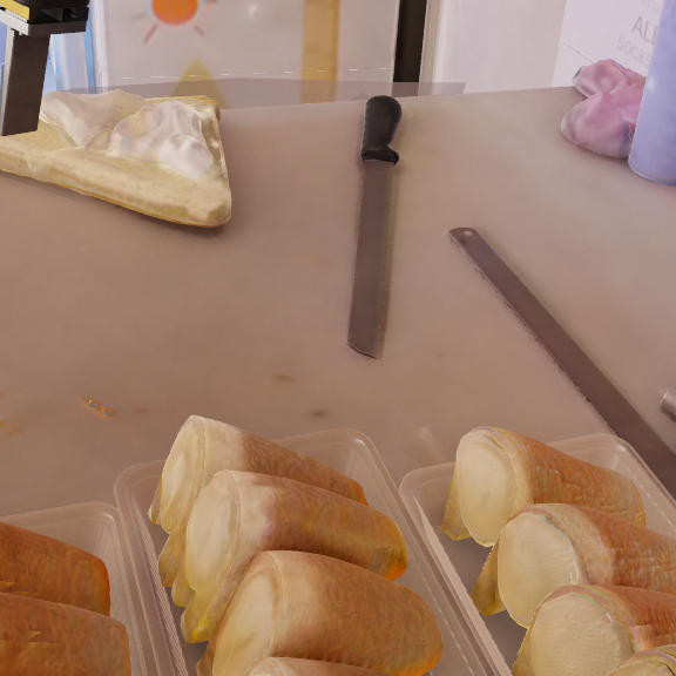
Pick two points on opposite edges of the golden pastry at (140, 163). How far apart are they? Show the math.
Physical size ≈ 14.8 cm
Endpoints: (27, 163), (225, 163)
Size in pixels = 225 − 27 = 198 px
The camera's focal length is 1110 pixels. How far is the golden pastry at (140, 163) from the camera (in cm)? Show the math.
Distance = focal length × physical size ÷ size in pixels = 1110 × 14.8 ÷ 198 = 83.0 cm
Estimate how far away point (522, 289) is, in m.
0.76
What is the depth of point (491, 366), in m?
0.68
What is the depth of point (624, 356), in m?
0.71
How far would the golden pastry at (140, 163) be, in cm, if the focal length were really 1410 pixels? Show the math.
Distance = focal length × physical size ÷ size in pixels = 1410 × 14.8 ÷ 198 = 105.4 cm
